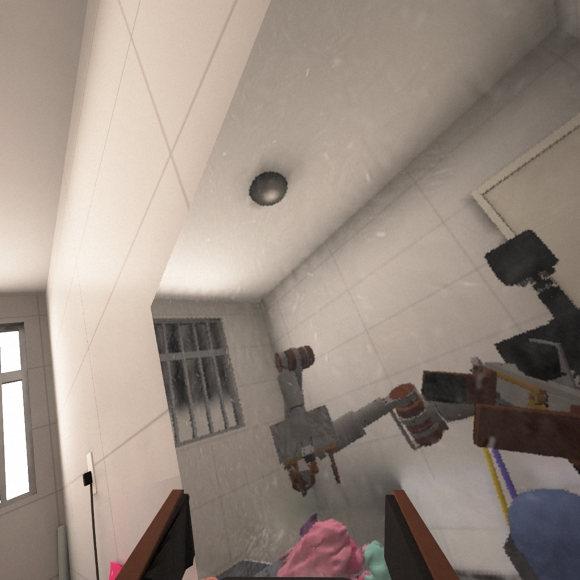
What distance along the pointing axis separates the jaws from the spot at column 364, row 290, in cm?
8.3 cm
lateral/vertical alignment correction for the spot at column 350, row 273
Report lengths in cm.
Right by 4.2 cm; up by 9.4 cm
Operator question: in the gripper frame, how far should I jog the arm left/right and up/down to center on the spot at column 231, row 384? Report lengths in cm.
Left by 6.1 cm; down by 2.3 cm
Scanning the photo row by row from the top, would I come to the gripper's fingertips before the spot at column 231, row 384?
No
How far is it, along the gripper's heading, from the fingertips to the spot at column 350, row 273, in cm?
9.1 cm
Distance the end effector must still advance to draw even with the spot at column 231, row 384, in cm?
19.1 cm
